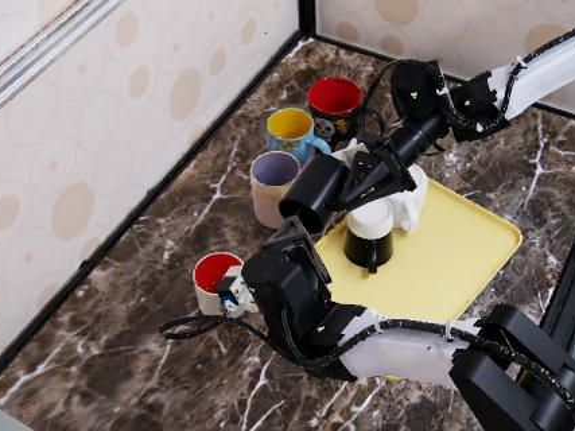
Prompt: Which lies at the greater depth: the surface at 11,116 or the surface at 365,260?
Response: the surface at 365,260

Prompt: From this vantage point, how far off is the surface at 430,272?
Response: about 1.3 meters

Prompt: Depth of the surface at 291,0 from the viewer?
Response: about 1.7 meters

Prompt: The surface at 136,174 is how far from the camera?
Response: about 1.4 meters

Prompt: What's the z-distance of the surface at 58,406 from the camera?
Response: about 1.1 meters

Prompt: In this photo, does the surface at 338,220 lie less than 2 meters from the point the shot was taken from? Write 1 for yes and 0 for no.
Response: 1

